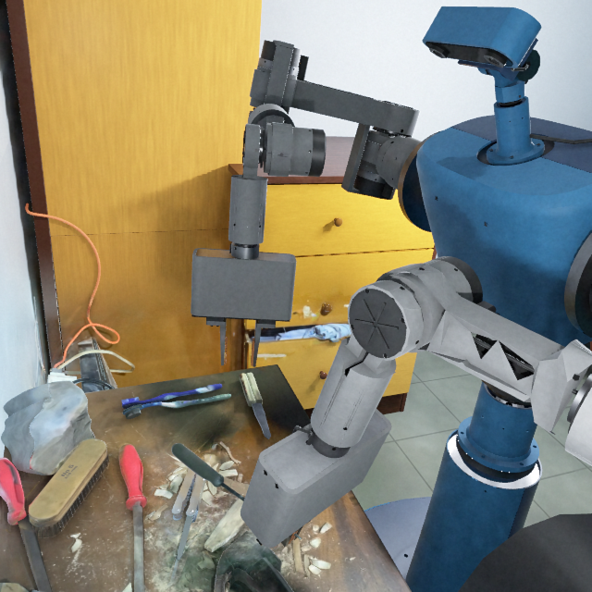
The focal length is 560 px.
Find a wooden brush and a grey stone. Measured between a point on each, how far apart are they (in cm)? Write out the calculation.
Wooden brush: at (62, 499), depth ≈ 69.0 cm
Grey stone: at (51, 411), depth ≈ 77.6 cm
Difference across the image ≈ 10.4 cm
Depth difference = 77.6 - 69.0 = 8.6 cm
Total distance = √(difference across the image² + depth difference²) = √(10.4² + 8.6²) = 13.5 cm
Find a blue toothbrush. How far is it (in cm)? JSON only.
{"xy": [128, 412], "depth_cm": 88.1}
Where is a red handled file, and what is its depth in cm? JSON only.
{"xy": [10, 487], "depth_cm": 71.2}
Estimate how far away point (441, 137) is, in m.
0.801
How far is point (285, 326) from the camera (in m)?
1.781
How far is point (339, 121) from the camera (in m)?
2.163
